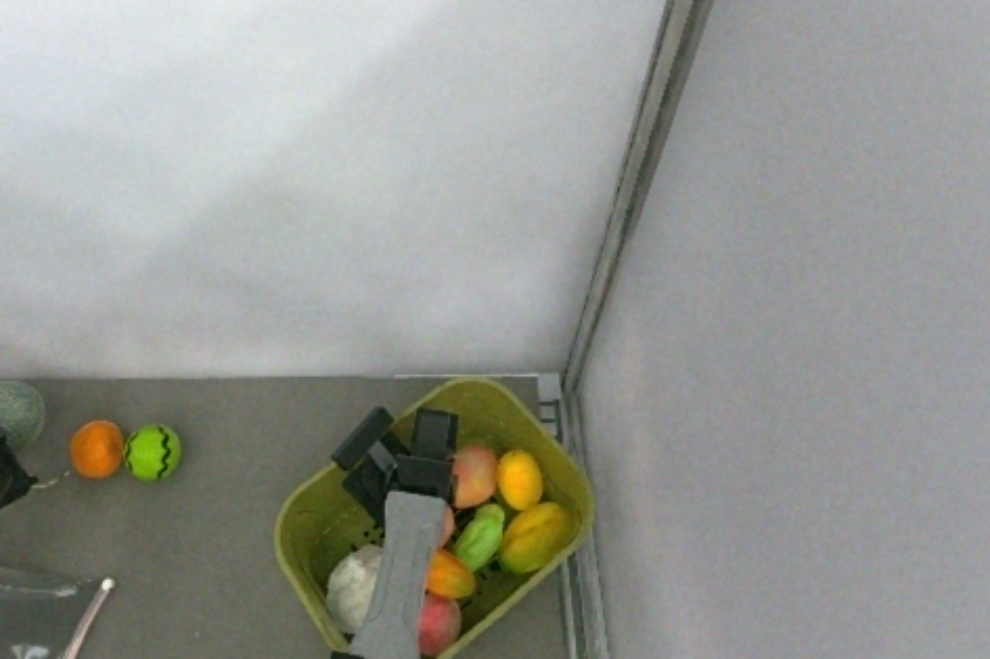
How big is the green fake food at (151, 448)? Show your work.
Real span ≈ 8.5 cm
Endpoints: (151, 424), (151, 481)
Apparent span = 481 - 424 = 57 px
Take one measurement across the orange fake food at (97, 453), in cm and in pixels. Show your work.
Real span ≈ 8.7 cm
Endpoints: (97, 420), (97, 476)
Apparent span = 476 - 420 = 56 px
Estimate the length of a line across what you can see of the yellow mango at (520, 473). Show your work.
Real span ≈ 8.7 cm
Endpoints: (520, 449), (520, 510)
Apparent span = 510 - 449 = 61 px
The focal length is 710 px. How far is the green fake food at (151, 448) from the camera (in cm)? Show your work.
Depth = focal length · real span / apparent span = 710 · 8.5 / 57 = 105.9 cm
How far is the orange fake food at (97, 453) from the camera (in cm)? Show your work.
Depth = focal length · real span / apparent span = 710 · 8.7 / 56 = 110.3 cm
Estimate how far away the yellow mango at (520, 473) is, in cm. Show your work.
Depth = focal length · real span / apparent span = 710 · 8.7 / 61 = 101.3 cm
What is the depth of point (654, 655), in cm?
78.8
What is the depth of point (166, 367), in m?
1.214
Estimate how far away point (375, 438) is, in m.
0.918
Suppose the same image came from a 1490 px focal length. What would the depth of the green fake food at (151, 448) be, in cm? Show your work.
Depth = focal length · real span / apparent span = 1490 · 8.5 / 57 = 222.2 cm
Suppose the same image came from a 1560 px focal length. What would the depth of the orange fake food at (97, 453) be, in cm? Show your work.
Depth = focal length · real span / apparent span = 1560 · 8.7 / 56 = 242.4 cm
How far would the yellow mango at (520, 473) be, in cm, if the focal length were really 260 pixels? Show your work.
Depth = focal length · real span / apparent span = 260 · 8.7 / 61 = 37.1 cm
